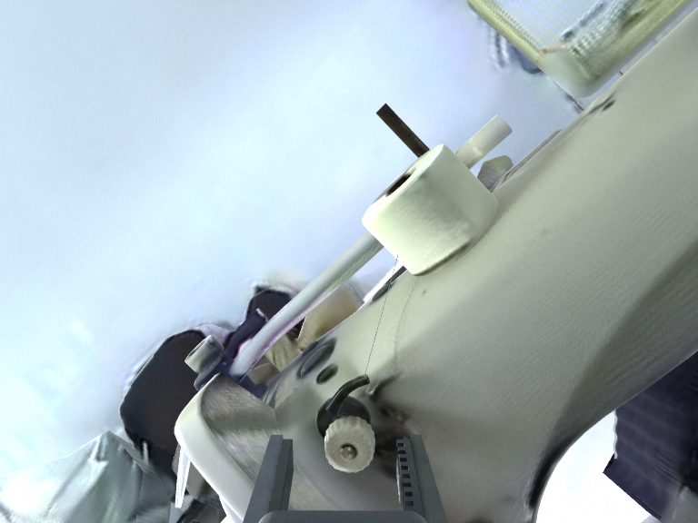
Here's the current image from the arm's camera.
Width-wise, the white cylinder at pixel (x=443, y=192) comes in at 4.0cm.
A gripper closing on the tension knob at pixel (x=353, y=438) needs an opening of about 1.5cm.
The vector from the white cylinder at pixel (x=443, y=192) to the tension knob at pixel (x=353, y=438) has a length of 8.6cm.
